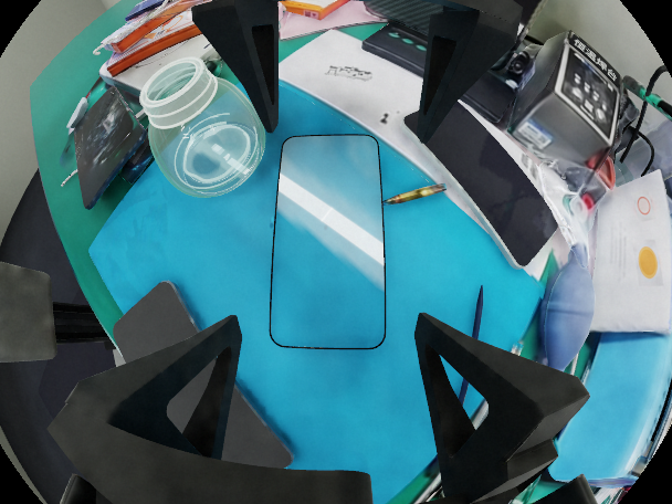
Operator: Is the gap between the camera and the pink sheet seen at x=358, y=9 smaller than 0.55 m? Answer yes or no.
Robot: yes
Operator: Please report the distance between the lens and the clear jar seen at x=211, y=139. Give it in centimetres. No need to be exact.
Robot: 12 cm
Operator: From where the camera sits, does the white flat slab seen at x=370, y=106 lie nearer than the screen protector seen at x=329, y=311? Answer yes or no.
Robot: no
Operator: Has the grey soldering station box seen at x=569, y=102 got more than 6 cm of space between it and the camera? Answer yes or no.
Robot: yes
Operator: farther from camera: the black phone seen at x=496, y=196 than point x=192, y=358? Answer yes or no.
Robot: yes
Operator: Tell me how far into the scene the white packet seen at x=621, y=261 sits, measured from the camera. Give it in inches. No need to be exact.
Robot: 6 in
